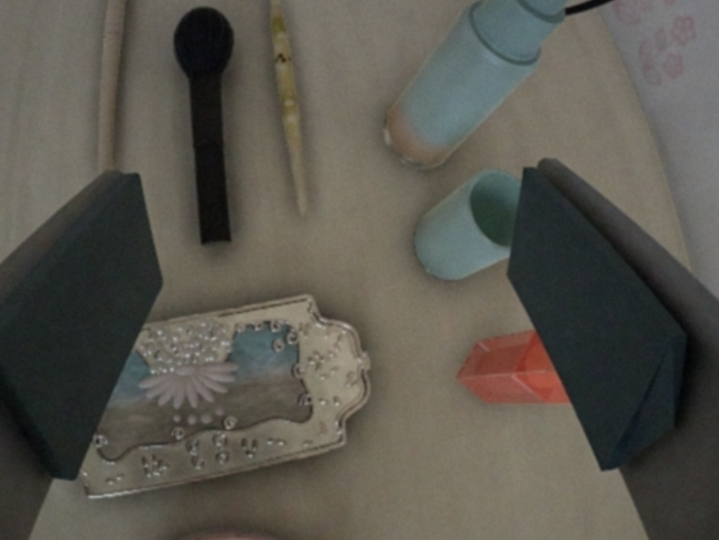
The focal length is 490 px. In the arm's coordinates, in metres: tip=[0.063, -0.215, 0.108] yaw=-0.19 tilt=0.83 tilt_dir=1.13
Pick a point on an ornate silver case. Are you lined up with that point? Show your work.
Ornate silver case: at (222, 387)
Spot straight below the gripper: (263, 313)
Offset right in the image ≈ -0.014 m
Offset up in the image ≈ -0.026 m
Image right, in the arm's axes = (cos(yaw), sin(yaw)) = (cos(-0.19), sin(-0.19)) = (0.982, -0.189)
Image up, in the arm's axes = (-sin(yaw), cos(yaw)) = (0.189, 0.982)
Move = offset right * image right + offset up * image up = -0.014 * (0.982, -0.189) + (-0.026) * (0.189, 0.982) = (-0.019, -0.023) m
New position = tip + move = (0.063, -0.215) + (-0.019, -0.023) = (0.044, -0.238) m
Length of the move = sqrt((-0.019)^2 + (-0.023)^2) = 0.030 m
Lined up (within 0.02 m)? 0.030 >= 0.02, so no
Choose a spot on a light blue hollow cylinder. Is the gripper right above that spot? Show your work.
Light blue hollow cylinder: at (465, 241)
Spot straight below the gripper: (263, 313)
Offset right in the image ≈ 0.069 m
Offset up in the image ≈ 0.023 m
Image right, in the arm's axes = (cos(yaw), sin(yaw)) = (cos(-0.19), sin(-0.19)) = (0.982, -0.189)
Image up, in the arm's axes = (-sin(yaw), cos(yaw)) = (0.189, 0.982)
Move = offset right * image right + offset up * image up = 0.069 * (0.982, -0.189) + 0.023 * (0.189, 0.982) = (0.072, 0.010) m
New position = tip + move = (0.063, -0.215) + (0.072, 0.010) = (0.135, -0.205) m
Length of the move = sqrt(0.072^2 + 0.010^2) = 0.073 m
Lined up (within 0.02 m)? 0.073 >= 0.02, so no
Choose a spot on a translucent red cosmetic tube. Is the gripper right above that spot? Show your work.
Translucent red cosmetic tube: at (496, 370)
Spot straight below the gripper: (263, 313)
Offset right in the image ≈ 0.084 m
Offset up in the image ≈ -0.023 m
Image right, in the arm's axes = (cos(yaw), sin(yaw)) = (cos(-0.19), sin(-0.19)) = (0.982, -0.189)
Image up, in the arm's axes = (-sin(yaw), cos(yaw)) = (0.189, 0.982)
Move = offset right * image right + offset up * image up = 0.084 * (0.982, -0.189) + (-0.023) * (0.189, 0.982) = (0.078, -0.038) m
New position = tip + move = (0.063, -0.215) + (0.078, -0.038) = (0.141, -0.253) m
Length of the move = sqrt(0.078^2 + (-0.038)^2) = 0.087 m
Lined up (within 0.02 m)? 0.087 >= 0.02, so no
